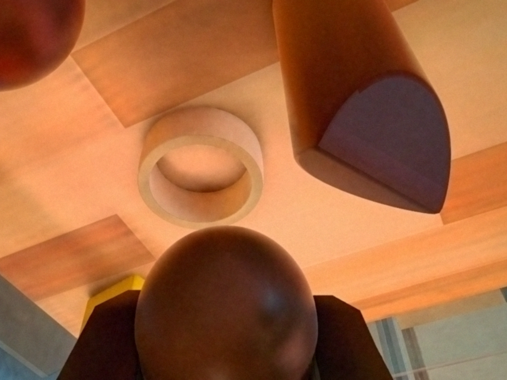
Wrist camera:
Q1. If the hand keeps moving straight where it points, how far until the fingertips are level with the light wooden ring?
a: 5 cm b: 23 cm c: 11 cm d: 47 cm
A1. a

Q2. Is the brown block @ x=351, y=58 less than 3 cm from the gripper's fingertips?
a: Yes b: No
A2. b

Q3. pointing line of jaws within 3.2 cm of the light wooden ring
a: Yes b: No
A3. a

